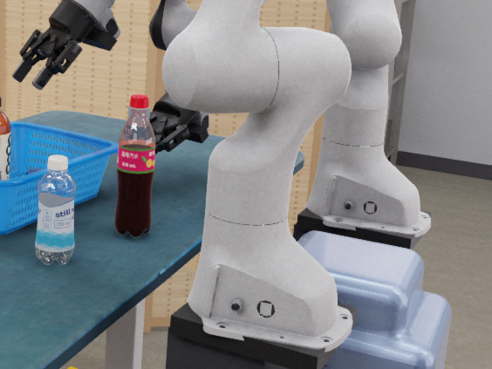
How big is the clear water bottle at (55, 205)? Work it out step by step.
Real size ~ 13.9 cm
Endpoints: (54, 260), (57, 171)
Size in pixels = sqrt((57 - 54)**2 + (260 - 171)**2) = 89 px
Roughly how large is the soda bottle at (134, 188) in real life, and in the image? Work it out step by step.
Real size ~ 21.8 cm
Endpoints: (132, 237), (138, 108)
Size in pixels = sqrt((138 - 132)**2 + (237 - 108)**2) = 129 px
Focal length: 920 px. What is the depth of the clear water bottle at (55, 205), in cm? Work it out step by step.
Distance from the camera = focal length * real size / size in pixels = 920 * 13.9 / 89 = 143.7 cm
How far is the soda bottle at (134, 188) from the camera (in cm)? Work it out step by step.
Distance from the camera = focal length * real size / size in pixels = 920 * 21.8 / 129 = 155.5 cm
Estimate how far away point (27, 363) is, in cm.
111.6
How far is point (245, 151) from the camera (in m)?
1.173
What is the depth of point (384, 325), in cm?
134.0
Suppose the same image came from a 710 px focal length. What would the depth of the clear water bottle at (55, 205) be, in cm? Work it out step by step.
Distance from the camera = focal length * real size / size in pixels = 710 * 13.9 / 89 = 110.9 cm
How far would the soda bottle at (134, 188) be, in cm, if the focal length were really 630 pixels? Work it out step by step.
Distance from the camera = focal length * real size / size in pixels = 630 * 21.8 / 129 = 106.5 cm
